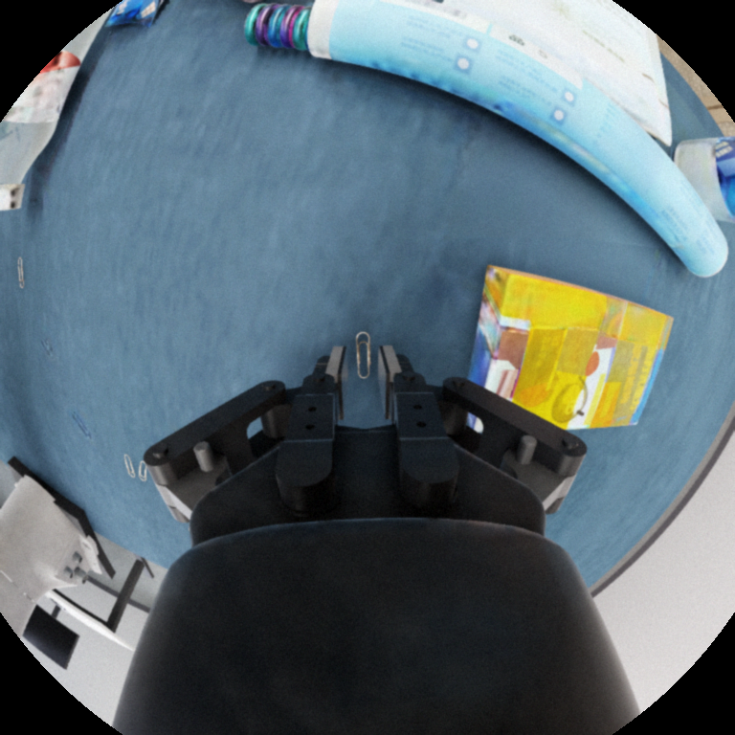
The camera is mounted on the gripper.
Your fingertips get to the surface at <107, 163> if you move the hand 0.165 metres to the left, 0.138 metres up and 0.018 metres forward.
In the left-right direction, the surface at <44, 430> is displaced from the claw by 0.354 metres to the left.
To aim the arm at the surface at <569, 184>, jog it 0.123 metres to the right and 0.110 metres up.
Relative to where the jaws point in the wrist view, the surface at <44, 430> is 0.078 metres down.
